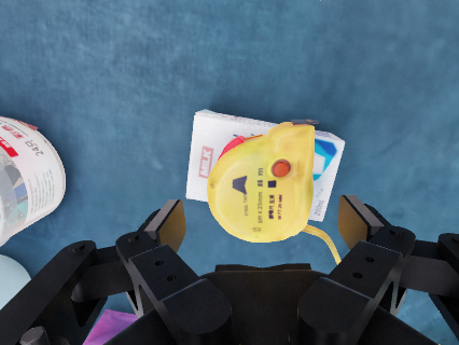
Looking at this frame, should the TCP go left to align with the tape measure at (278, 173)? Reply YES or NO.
NO
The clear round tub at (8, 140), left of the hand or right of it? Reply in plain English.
From the hand's current position, the clear round tub at (8, 140) is to the left.
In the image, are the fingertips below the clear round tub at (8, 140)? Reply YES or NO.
YES.
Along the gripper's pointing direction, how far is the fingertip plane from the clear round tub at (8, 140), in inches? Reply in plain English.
The approach-axis offset between the TCP and the clear round tub at (8, 140) is 2.0 inches.
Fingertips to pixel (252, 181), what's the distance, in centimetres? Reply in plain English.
The gap between the jaw tips and pixel (252, 181) is about 1.7 centimetres.
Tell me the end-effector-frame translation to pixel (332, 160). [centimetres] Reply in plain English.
The TCP reaches pixel (332, 160) after a tool-frame translation of 5.1 centimetres right, 1.8 centimetres up and 4.5 centimetres forward.
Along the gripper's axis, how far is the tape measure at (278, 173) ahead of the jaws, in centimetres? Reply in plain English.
Projected onto the approach axis, the distance from the fingertips to the tape measure at (278, 173) comes to 0.9 centimetres.
